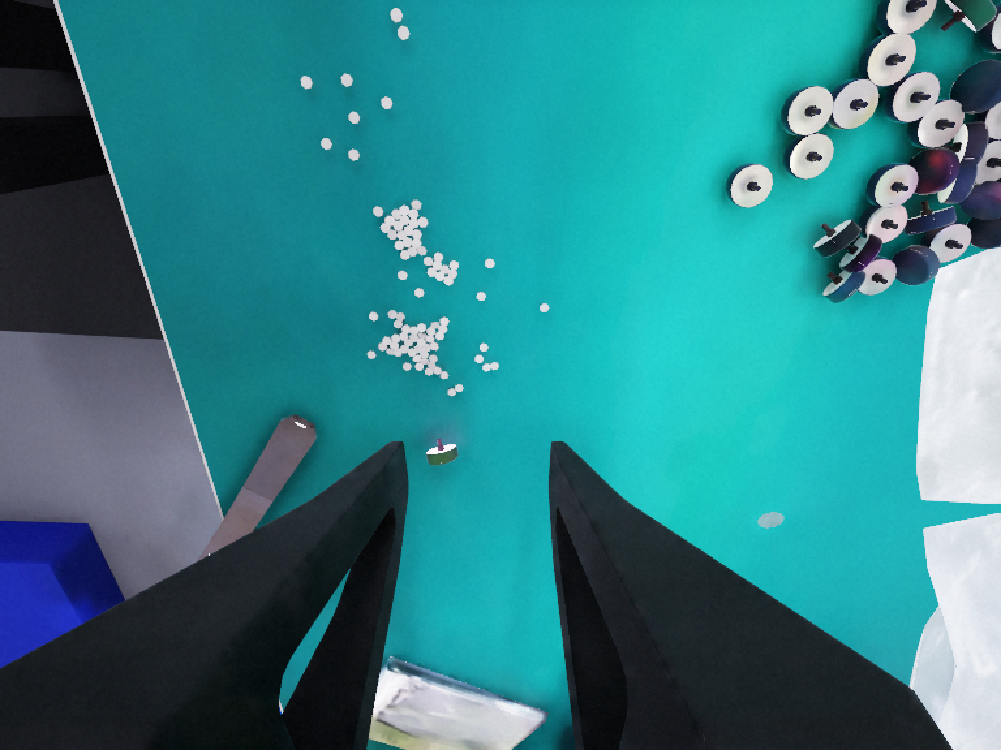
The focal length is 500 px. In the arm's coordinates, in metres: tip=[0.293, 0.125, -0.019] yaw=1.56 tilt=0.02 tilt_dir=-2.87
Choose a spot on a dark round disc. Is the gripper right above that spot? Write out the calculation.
Dark round disc: at (931, 166)
Where the gripper would land: (482, 408)
Gap right in the image: about 0.091 m
Gap up in the image: about 0.061 m
Image right, in the arm's axes = (cos(yaw), sin(yaw)) = (cos(1.56), sin(1.56)) = (0.011, 1.000)
Image up, in the arm's axes = (-sin(yaw), cos(yaw)) = (-1.000, 0.011)
Move = gap right * image right + gap up * image up = 0.091 * (0.011, 1.000) + 0.061 * (-1.000, 0.011) = (-0.060, 0.092) m
Target = tip + move = (0.293, 0.125) + (-0.060, 0.092) = (0.233, 0.217) m
Distance to move = sqrt((-0.060)^2 + 0.092^2) = 0.110 m
Lined up (within 0.02 m)? 0.110 >= 0.02, so no
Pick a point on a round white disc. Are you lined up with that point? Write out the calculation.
Round white disc: at (899, 175)
Where the gripper would land: (482, 408)
Gap right in the image: about 0.087 m
Gap up in the image: about 0.059 m
Image right, in the arm's axes = (cos(yaw), sin(yaw)) = (cos(1.56), sin(1.56)) = (0.011, 1.000)
Image up, in the arm's axes = (-sin(yaw), cos(yaw)) = (-1.000, 0.011)
Move = gap right * image right + gap up * image up = 0.087 * (0.011, 1.000) + 0.059 * (-1.000, 0.011) = (-0.058, 0.088) m
Target = tip + move = (0.293, 0.125) + (-0.058, 0.088) = (0.235, 0.213) m
Distance to move = sqrt((-0.058)^2 + 0.088^2) = 0.105 m
Lined up (within 0.02 m)? 0.105 >= 0.02, so no
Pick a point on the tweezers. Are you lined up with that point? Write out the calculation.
Tweezers: at (260, 487)
Where the gripper would land: (482, 408)
Gap right in the image: about -0.064 m
Gap up in the image: about -0.025 m
Image right, in the arm's axes = (cos(yaw), sin(yaw)) = (cos(1.56), sin(1.56)) = (0.011, 1.000)
Image up, in the arm's axes = (-sin(yaw), cos(yaw)) = (-1.000, 0.011)
Move = gap right * image right + gap up * image up = -0.064 * (0.011, 1.000) + (-0.025) * (-1.000, 0.011) = (0.024, -0.064) m
Target = tip + move = (0.293, 0.125) + (0.024, -0.064) = (0.317, 0.061) m
Distance to move = sqrt(0.024^2 + (-0.064)^2) = 0.068 m
Lined up (within 0.02 m)? 0.068 >= 0.02, so no
